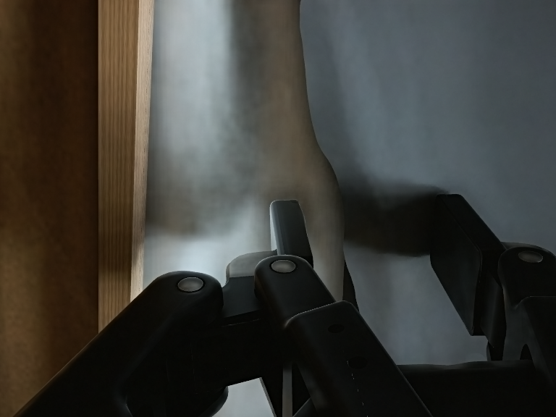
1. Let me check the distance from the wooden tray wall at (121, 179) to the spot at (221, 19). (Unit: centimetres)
4.8
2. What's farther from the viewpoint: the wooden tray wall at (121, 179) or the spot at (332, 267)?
spot at (332, 267)
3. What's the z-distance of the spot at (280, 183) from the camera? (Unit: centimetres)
17.8
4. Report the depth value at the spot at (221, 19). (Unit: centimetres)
15.4
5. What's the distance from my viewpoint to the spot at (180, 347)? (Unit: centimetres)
11.5
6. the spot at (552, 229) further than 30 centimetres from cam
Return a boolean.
False
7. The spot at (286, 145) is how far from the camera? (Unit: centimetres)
17.3
